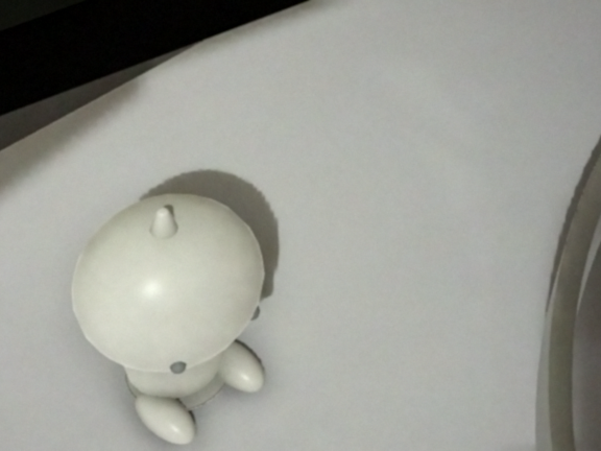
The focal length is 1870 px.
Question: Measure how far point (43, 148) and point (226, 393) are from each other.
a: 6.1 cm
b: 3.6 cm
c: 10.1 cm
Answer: c

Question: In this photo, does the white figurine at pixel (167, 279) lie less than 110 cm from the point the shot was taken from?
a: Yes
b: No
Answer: a

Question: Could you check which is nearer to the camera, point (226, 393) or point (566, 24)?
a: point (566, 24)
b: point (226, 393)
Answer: b

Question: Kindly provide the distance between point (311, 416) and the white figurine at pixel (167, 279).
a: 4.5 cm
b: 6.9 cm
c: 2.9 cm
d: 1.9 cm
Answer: b

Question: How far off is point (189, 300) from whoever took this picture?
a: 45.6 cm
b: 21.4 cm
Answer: a

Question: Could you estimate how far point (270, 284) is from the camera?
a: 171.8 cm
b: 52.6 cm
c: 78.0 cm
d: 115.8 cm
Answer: b

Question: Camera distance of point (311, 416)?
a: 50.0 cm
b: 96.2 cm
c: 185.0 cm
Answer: a

